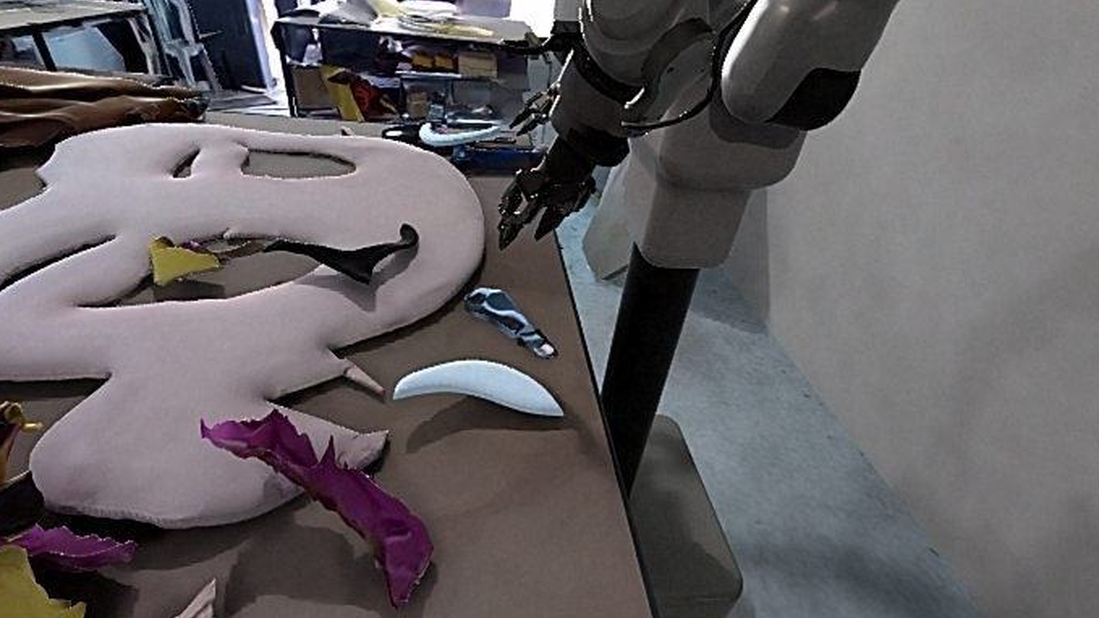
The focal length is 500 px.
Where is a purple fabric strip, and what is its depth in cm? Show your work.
Location: (288, 453)
Endpoints: (246, 417), (422, 574)
Apparent size = √((422 - 246)² + (574 - 417)²) = 236 px
Real size ≈ 19.5 cm
Distance = focal length × real size / apparent size = 500 × 19.5 / 236 = 41.3 cm
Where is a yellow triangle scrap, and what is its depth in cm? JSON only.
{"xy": [164, 267], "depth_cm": 62.9}
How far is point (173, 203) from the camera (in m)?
0.80
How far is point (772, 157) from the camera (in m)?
0.66
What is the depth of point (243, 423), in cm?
40.8
